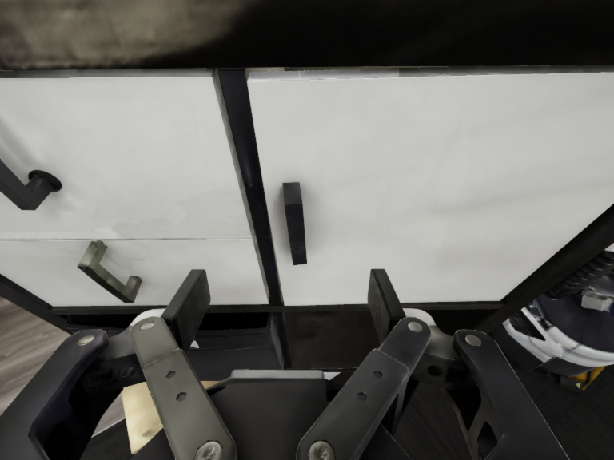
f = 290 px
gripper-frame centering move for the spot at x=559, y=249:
Right 30.0 centimetres / down 7.0 centimetres.
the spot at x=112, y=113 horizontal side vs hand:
Left.
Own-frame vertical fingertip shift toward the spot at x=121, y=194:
Up.
